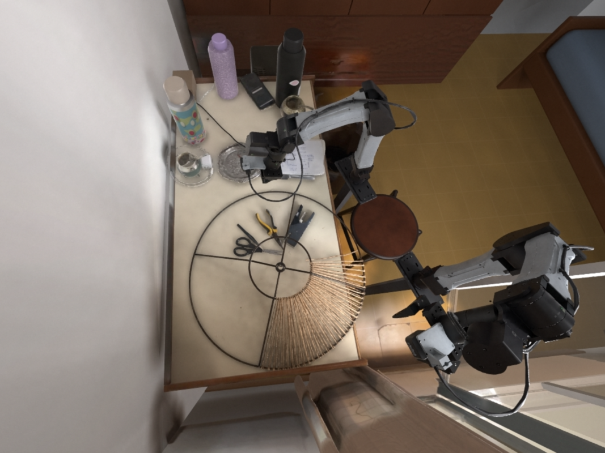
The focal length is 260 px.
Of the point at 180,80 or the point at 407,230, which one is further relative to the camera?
the point at 407,230

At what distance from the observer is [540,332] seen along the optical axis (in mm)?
442

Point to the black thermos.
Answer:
(288, 82)

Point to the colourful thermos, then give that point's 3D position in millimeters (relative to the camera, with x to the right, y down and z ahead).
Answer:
(190, 122), at (-409, -381, 910)

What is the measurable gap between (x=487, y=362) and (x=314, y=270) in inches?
19.05

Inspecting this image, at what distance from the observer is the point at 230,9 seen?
1.50m

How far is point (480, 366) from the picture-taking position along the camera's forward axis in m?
0.44

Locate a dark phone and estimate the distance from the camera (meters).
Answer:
[265, 95], 1.140 meters

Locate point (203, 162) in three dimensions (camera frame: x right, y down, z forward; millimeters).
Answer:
(-391, -249, 982)

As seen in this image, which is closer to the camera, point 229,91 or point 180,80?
point 180,80

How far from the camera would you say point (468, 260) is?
0.77 meters

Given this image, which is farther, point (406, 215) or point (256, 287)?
point (406, 215)

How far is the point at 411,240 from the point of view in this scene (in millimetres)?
1354

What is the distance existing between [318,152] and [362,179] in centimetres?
21.6

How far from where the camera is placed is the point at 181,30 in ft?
4.66

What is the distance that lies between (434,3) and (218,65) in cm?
155.1

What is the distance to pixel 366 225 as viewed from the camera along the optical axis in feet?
4.41

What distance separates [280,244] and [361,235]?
20.87 inches

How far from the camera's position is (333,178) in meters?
1.65

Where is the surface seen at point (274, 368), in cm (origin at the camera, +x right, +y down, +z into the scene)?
(-9.4, 45.7, 82.3)
